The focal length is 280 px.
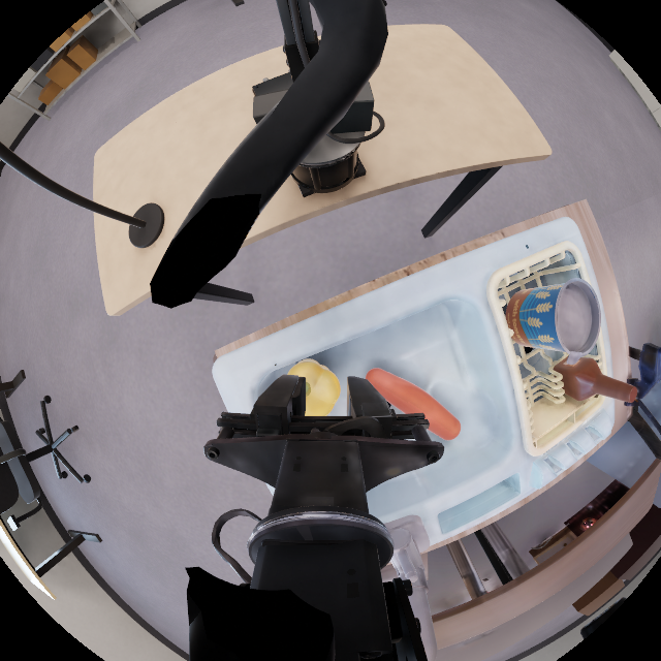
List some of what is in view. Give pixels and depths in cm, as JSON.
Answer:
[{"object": "yellow dish rack", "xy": [546, 413], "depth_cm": 21.4}, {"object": "reddish-brown bottle", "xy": [584, 386], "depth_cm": 18.0}]

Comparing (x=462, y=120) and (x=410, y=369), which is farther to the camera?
(x=462, y=120)

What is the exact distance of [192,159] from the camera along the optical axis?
327mm

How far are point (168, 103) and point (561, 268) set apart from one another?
65.7cm

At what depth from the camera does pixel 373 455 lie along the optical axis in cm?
10.0

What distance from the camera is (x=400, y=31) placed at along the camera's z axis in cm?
29.3

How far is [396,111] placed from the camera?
0.31 m

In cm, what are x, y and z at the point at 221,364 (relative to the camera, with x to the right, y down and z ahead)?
(-9.2, 2.8, 21.9)

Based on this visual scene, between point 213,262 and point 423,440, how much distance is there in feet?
0.37

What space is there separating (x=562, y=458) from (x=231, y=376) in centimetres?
32.9

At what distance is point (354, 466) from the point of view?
83mm

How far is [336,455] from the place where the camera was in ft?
0.29

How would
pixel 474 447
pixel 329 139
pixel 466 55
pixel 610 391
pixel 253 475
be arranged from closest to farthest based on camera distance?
pixel 253 475
pixel 610 391
pixel 329 139
pixel 474 447
pixel 466 55

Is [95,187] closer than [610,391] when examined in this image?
No

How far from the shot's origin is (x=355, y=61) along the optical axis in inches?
0.58

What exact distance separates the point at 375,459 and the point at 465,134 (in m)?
0.43

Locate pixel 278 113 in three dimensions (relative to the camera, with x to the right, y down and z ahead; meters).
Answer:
(-0.004, -0.016, 0.016)

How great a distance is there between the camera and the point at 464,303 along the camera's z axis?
0.22 m
